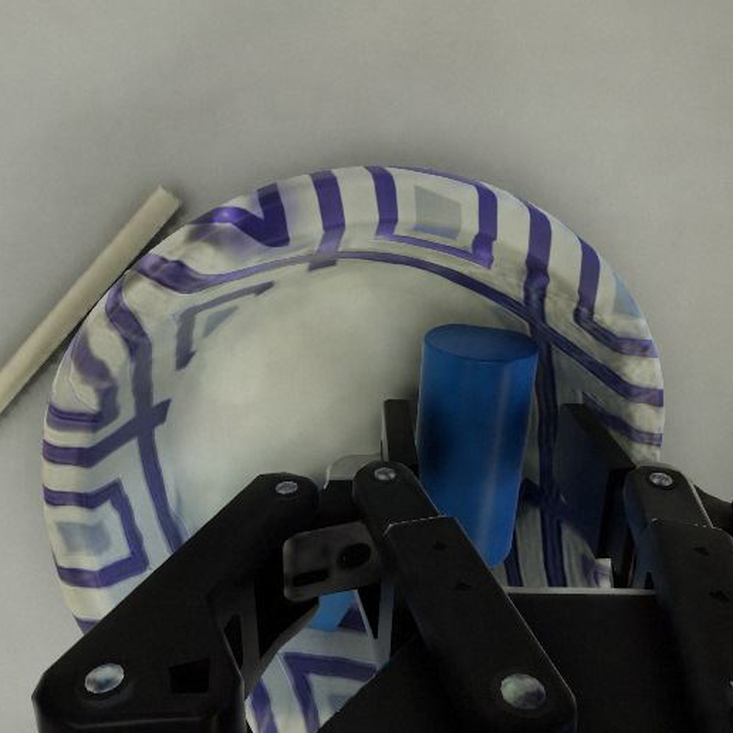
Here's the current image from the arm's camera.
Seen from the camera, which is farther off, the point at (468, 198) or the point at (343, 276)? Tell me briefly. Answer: The point at (343, 276) is further.
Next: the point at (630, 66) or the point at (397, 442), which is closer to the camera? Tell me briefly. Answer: The point at (397, 442) sits closer.
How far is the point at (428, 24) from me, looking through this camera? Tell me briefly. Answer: I'd estimate 15.1 centimeters.
